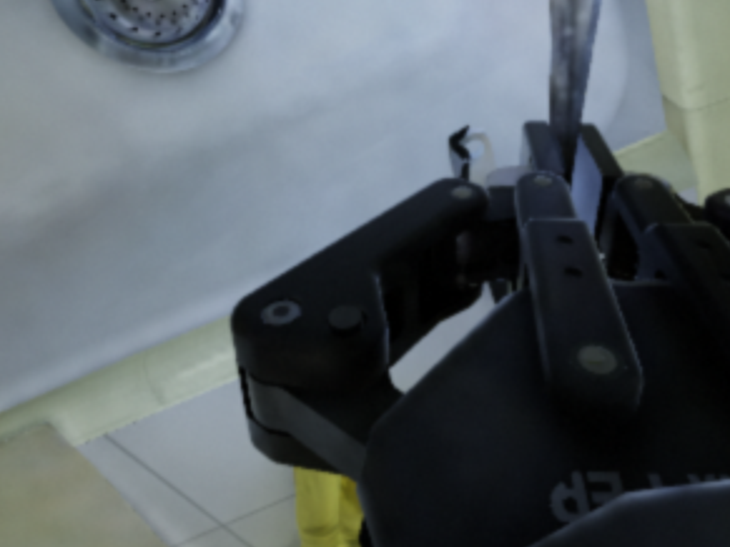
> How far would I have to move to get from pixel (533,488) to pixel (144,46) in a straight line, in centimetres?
About 39 cm
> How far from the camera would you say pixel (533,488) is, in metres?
About 0.07 m
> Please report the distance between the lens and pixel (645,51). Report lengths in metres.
About 0.23 m
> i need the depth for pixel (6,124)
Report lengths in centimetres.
About 41 cm
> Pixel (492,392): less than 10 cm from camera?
Yes
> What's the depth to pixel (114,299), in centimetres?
About 35 cm
